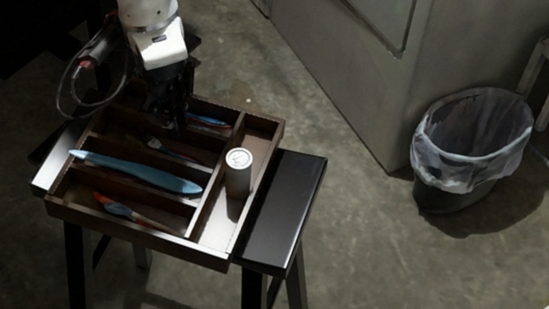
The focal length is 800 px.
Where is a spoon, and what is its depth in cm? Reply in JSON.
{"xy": [112, 209], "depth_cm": 127.1}
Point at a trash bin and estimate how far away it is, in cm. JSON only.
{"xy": [470, 147], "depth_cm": 217.6}
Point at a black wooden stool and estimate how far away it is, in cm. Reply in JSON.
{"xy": [282, 184], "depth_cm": 133.5}
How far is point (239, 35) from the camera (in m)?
2.527
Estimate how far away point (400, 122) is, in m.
2.031
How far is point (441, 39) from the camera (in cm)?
182.9
